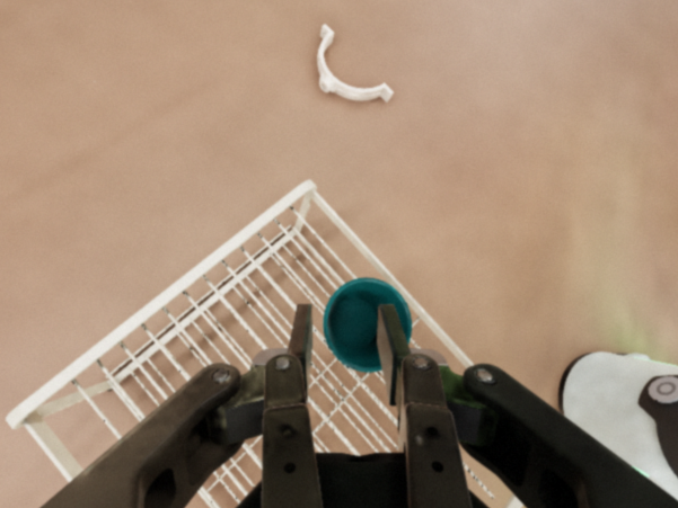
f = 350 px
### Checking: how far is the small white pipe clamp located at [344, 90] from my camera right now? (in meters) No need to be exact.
0.49

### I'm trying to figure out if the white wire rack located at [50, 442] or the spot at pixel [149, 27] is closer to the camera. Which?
white wire rack located at [50, 442]

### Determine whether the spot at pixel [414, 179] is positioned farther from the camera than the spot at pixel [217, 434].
yes

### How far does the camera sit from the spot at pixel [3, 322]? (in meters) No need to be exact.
0.37

